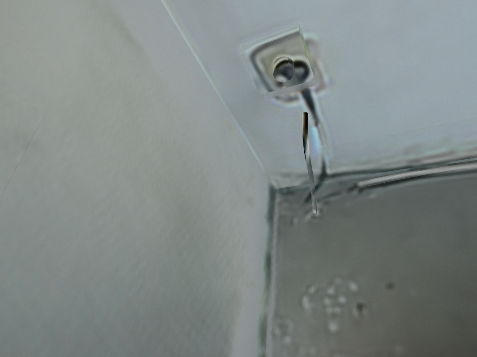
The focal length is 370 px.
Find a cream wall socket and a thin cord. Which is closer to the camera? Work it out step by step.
Cream wall socket: pixel (293, 47), depth ≈ 47.2 cm
Thin cord: pixel (313, 194), depth ≈ 62.3 cm
Comparison: 47.2 < 62.3
Closer to the camera: cream wall socket
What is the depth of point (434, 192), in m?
0.607
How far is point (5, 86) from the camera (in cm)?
25.6
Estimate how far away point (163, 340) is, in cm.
36.8
